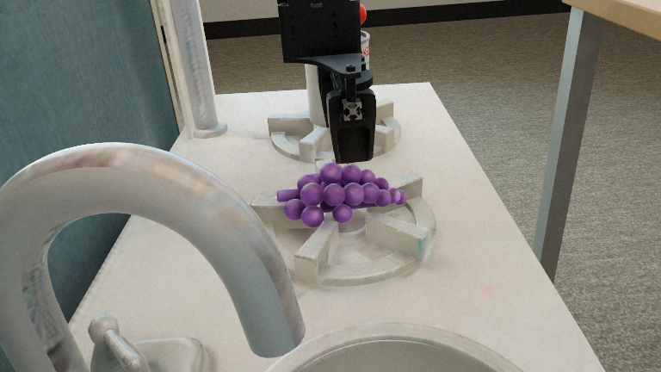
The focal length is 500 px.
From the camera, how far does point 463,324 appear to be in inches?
11.01

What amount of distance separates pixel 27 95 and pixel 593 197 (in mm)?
1313

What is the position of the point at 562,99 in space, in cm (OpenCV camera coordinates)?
(25.6, -9.5, 54.7)

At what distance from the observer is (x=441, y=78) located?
216.4cm

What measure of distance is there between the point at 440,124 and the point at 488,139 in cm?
117.2

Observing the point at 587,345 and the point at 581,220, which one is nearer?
the point at 587,345

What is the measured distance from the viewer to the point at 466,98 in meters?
1.945

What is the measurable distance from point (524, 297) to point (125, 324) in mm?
237

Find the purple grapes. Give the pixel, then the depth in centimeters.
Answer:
(336, 191), 33.3 centimeters

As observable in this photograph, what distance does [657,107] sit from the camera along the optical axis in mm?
1776

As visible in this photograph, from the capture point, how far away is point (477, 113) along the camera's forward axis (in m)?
1.813

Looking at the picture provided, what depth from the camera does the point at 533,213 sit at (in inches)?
49.01

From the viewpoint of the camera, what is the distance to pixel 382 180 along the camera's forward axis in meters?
0.349

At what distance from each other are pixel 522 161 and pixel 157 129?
120.2 cm

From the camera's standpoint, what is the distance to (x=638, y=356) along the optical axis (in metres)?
0.855

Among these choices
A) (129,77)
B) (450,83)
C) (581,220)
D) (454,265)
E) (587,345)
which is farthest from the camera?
(450,83)

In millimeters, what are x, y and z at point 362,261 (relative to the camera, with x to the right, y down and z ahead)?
(22, 50, 331)

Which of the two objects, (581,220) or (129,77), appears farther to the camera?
(581,220)
